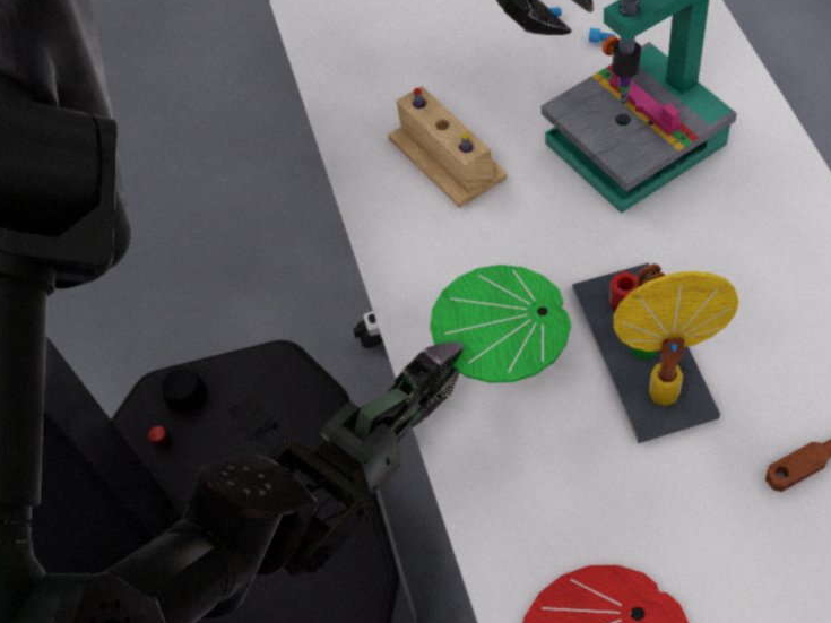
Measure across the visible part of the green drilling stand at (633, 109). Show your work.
Physical span ≈ 22.3 cm
Edge pixels: (576, 172), (704, 34)
Span in the image = √((704 - 576)² + (172 - 34)²) = 188 px
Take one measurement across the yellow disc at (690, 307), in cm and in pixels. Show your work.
Physical span ≈ 12.5 cm
Edge pixels: (614, 318), (738, 301)
Span in the image = √((738 - 614)² + (318 - 301)²) = 125 px
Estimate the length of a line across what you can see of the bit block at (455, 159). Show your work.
Physical span ≈ 15.7 cm
Edge pixels: (397, 103), (487, 190)
Span in the image = √((487 - 397)² + (190 - 103)²) = 125 px
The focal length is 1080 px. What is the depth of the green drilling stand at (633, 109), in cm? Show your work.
Distance = focal length · physical span / span in the image = 1080 · 22.3 / 188 = 128.1 cm
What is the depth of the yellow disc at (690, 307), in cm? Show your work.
Distance = focal length · physical span / span in the image = 1080 · 12.5 / 125 = 108.0 cm
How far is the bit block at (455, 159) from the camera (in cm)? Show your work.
Distance = focal length · physical span / span in the image = 1080 · 15.7 / 125 = 135.6 cm
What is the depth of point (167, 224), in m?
2.318
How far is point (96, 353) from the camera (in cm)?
215.5
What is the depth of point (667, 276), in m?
1.014
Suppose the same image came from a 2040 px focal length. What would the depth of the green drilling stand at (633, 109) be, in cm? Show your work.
Distance = focal length · physical span / span in the image = 2040 · 22.3 / 188 = 242.0 cm
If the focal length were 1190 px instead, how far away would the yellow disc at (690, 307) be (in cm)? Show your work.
Distance = focal length · physical span / span in the image = 1190 · 12.5 / 125 = 119.0 cm
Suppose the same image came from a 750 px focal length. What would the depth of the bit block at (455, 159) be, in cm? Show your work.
Distance = focal length · physical span / span in the image = 750 · 15.7 / 125 = 94.2 cm
